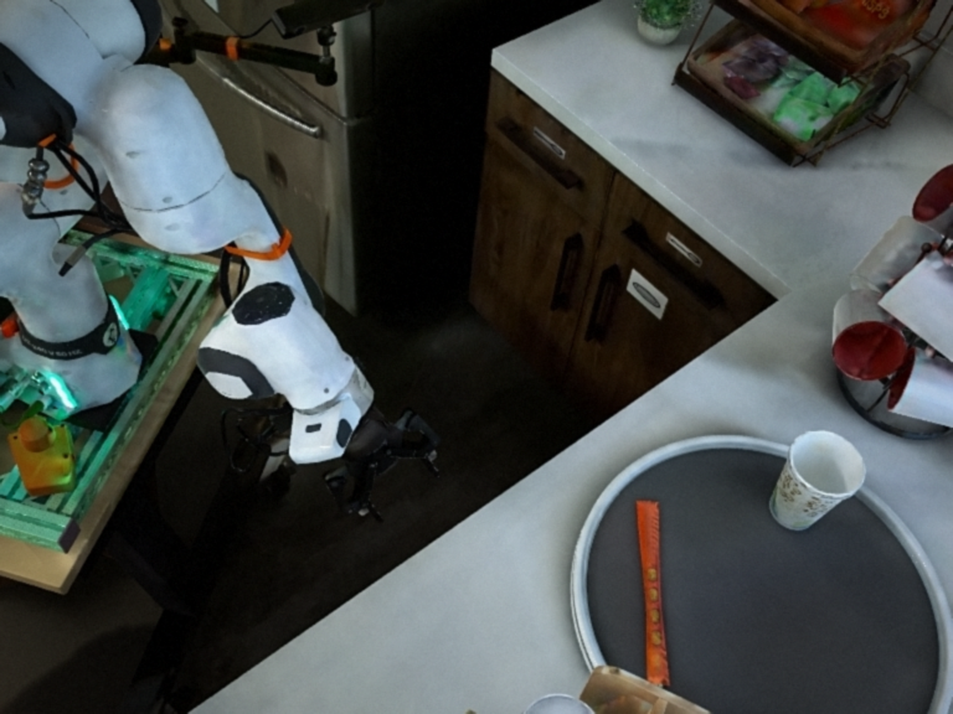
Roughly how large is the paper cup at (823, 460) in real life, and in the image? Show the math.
Physical size ≈ 8.9 cm
Edges: (799, 436), (854, 491)
Size in the image = √((854 - 799)² + (491 - 436)²) = 78 px
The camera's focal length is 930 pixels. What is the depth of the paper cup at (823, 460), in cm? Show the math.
Depth = focal length × physical size / size in the image = 930 × 8.9 / 78 = 106.1 cm
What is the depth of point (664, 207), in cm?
161.5
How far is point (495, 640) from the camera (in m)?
1.099
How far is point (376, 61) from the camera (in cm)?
177.9
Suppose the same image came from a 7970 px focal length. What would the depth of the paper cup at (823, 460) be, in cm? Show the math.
Depth = focal length × physical size / size in the image = 7970 × 8.9 / 78 = 909.4 cm
